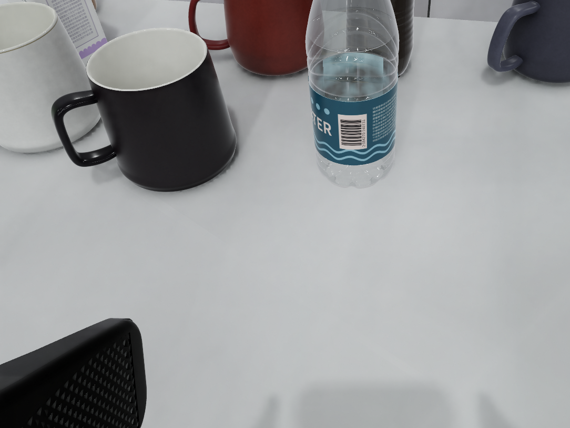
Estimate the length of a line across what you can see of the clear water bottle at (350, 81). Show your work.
Real size ≈ 5.8 cm
Opposite edges: (308, 81), (398, 81)
Size in pixels = 398 − 308 = 90 px
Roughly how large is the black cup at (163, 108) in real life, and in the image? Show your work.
Real size ≈ 11.5 cm
Opposite edges: (61, 142), (221, 90)
Size in pixels = √((221 − 61)² + (142 − 90)²) = 168 px
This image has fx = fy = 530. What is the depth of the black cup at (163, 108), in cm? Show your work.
Depth = focal length × real size ÷ size in pixels = 530 × 11.5 ÷ 168 = 36.3 cm
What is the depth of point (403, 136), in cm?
43.6
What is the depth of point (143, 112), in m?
0.35
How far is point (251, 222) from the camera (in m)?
0.38
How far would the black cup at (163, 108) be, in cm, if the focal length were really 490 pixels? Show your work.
Depth = focal length × real size ÷ size in pixels = 490 × 11.5 ÷ 168 = 33.5 cm
